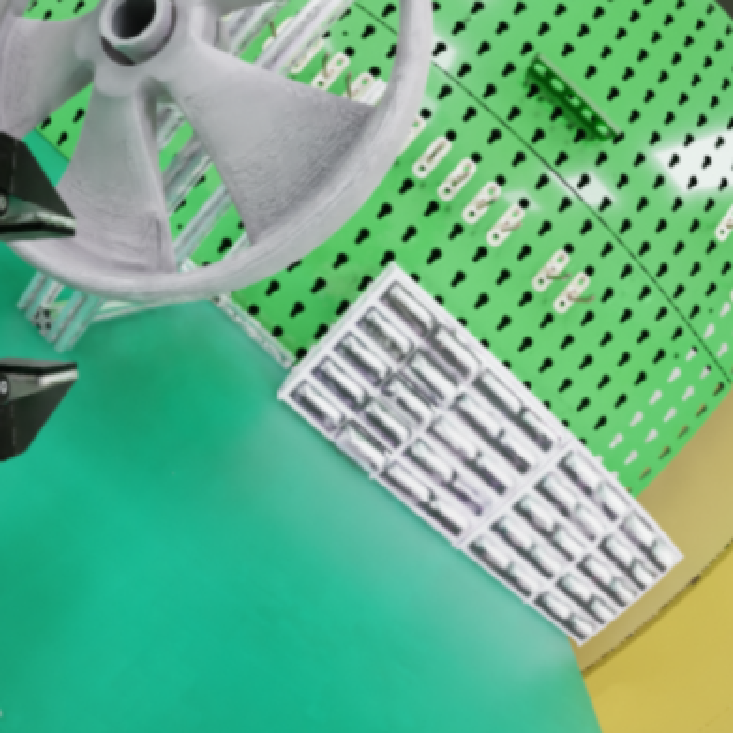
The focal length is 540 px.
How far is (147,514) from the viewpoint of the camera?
0.335m

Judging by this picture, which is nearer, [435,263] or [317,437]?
[317,437]

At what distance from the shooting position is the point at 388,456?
68.3 centimetres

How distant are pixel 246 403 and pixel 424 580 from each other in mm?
288

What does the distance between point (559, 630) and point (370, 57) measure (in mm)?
945

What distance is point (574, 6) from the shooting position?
26.93 inches

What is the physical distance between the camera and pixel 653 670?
83.4 cm

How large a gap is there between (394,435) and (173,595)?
16.60 inches

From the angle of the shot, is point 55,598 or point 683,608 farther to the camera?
point 683,608

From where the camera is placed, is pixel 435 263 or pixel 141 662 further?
pixel 435 263

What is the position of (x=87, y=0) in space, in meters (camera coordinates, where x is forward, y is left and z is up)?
(0.675, 0.465, 0.629)

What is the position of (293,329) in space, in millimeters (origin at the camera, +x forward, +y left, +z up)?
(815, 112, 57)

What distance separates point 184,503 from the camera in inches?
14.85

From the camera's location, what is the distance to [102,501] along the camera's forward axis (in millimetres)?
310

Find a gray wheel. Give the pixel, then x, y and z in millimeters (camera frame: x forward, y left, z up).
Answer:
(282, 134), at (244, 40, 114)

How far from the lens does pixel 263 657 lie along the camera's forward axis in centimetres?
31.3

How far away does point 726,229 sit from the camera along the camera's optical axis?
0.764m

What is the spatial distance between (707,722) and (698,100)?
129.3cm
